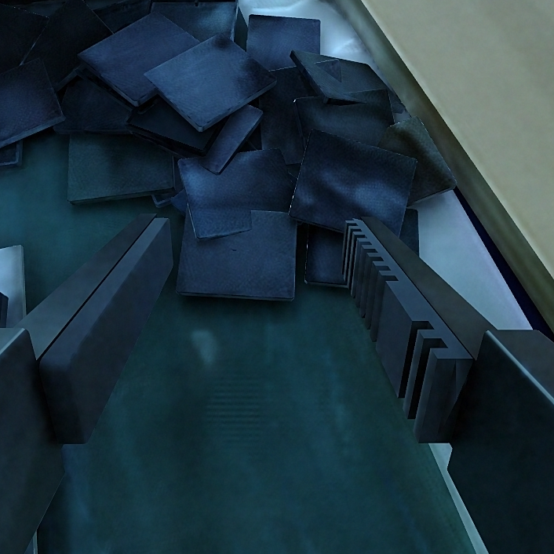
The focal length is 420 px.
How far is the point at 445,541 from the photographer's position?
9.3 centimetres

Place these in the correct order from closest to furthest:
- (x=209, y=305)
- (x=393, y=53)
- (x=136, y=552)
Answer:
(x=136, y=552)
(x=209, y=305)
(x=393, y=53)

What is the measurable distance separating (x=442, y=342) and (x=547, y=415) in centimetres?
1.5

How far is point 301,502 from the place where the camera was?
9.5cm

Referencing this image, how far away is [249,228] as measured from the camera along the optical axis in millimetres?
116

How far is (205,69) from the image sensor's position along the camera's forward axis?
127mm

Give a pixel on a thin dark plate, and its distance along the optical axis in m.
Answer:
[267,270], 0.112 m

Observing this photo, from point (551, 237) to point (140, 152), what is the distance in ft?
0.38

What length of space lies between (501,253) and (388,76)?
71 millimetres

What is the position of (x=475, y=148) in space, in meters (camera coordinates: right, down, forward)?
(0.057, -0.037, 0.122)

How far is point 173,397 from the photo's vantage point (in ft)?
0.34

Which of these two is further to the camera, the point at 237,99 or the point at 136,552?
the point at 237,99

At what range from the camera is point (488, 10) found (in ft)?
0.47

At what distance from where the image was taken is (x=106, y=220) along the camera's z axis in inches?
4.83

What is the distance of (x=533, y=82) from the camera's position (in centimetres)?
13.2

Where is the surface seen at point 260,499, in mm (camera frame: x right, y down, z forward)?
(-4, 51, 95)

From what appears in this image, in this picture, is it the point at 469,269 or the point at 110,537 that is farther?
the point at 469,269

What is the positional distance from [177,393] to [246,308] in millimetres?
28
